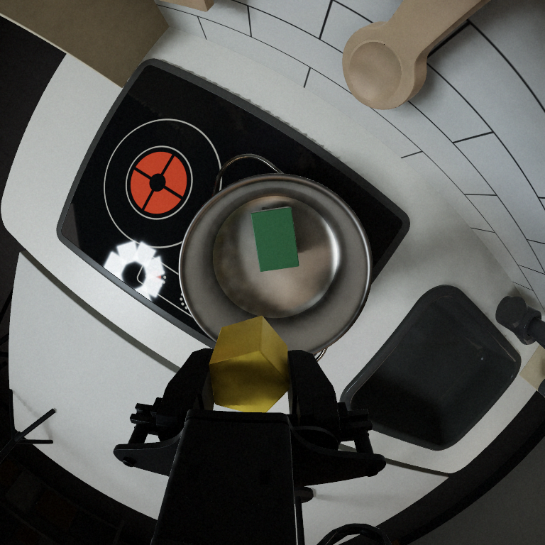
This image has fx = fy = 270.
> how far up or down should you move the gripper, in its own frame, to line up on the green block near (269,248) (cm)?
5 cm up
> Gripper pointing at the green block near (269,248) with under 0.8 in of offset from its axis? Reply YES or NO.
NO
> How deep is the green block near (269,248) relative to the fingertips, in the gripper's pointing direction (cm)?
6 cm
